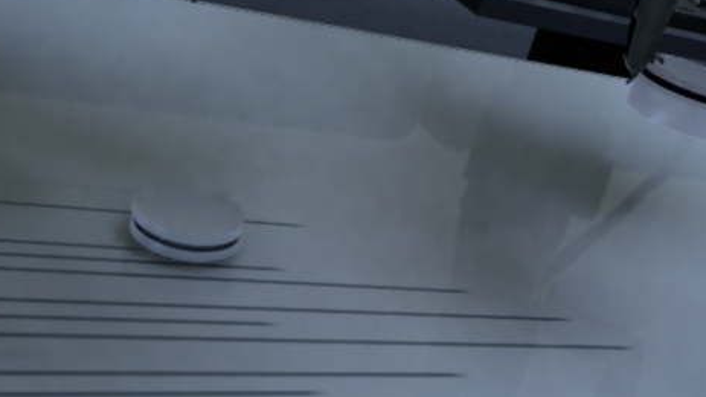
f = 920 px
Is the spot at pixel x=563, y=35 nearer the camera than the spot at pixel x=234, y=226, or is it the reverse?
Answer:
From the camera's viewpoint, the closer of the spot at pixel x=563, y=35 and the spot at pixel x=234, y=226 is the spot at pixel x=234, y=226.
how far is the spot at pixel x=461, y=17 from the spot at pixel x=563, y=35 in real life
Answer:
The direct distance between the spot at pixel x=563, y=35 and the spot at pixel x=461, y=17 works out to 30.0 cm.
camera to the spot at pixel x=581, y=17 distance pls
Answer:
The camera's distance to the spot at pixel x=581, y=17 comes out to 50.4 cm.
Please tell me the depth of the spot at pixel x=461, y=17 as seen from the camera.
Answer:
The z-distance from the camera to the spot at pixel x=461, y=17 is 84.7 cm.
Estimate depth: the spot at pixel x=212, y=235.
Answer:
As far as I can tell, the spot at pixel x=212, y=235 is 16.1 cm from the camera.
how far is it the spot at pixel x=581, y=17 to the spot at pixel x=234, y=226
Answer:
The distance of the spot at pixel x=581, y=17 from the spot at pixel x=234, y=226 is about 38.4 cm.
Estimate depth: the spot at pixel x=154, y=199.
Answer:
From the lens, the spot at pixel x=154, y=199 is about 16.7 cm away.
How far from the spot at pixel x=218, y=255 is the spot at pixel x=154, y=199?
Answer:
As the crow flies, the spot at pixel x=154, y=199 to the spot at pixel x=218, y=255 is 1.6 cm.
